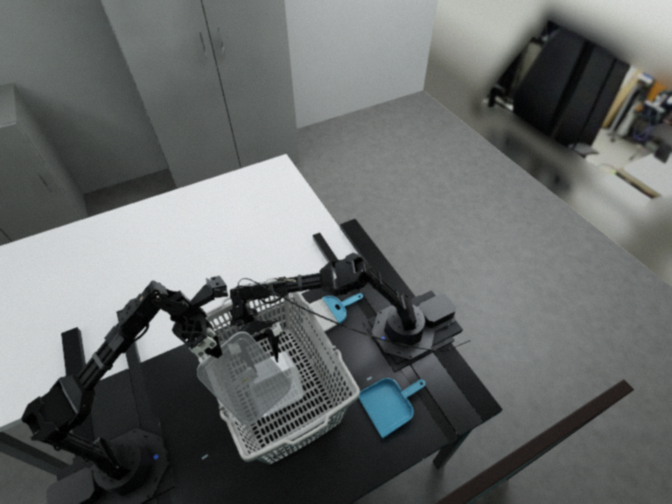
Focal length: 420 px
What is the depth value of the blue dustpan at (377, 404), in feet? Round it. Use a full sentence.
The range from the camera to the blue dustpan at (377, 404) is 4 ft.
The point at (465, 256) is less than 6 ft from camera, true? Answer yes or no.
no
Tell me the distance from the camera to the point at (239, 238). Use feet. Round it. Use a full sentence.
Relative to the camera, the point at (239, 238) sits at a depth of 6 ft.
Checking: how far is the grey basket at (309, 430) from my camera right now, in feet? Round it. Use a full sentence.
The grey basket at (309, 430) appears at a camera distance of 3 ft.
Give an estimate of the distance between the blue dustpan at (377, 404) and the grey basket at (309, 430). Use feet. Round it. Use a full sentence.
The 3D distance between the blue dustpan at (377, 404) and the grey basket at (309, 430) comes to 1 ft.
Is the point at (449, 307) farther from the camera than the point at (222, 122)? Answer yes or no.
no
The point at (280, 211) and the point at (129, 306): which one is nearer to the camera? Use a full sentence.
Between the point at (280, 211) and the point at (129, 306), the one more in the foreground is the point at (129, 306).
